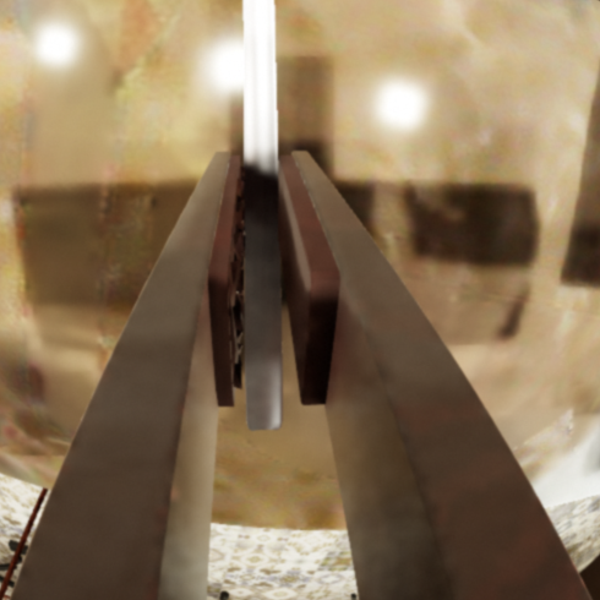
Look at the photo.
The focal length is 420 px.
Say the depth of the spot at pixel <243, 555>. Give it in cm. roughly 159.1 centimetres
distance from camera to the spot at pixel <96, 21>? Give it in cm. roughly 8.8 centimetres
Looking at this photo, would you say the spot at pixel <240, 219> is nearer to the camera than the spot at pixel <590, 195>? yes
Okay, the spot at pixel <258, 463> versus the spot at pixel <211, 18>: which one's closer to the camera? the spot at pixel <211, 18>
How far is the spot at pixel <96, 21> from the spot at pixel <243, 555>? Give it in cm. roughly 192.0 centimetres
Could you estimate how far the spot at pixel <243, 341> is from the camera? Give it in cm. roughly 13.9 centimetres
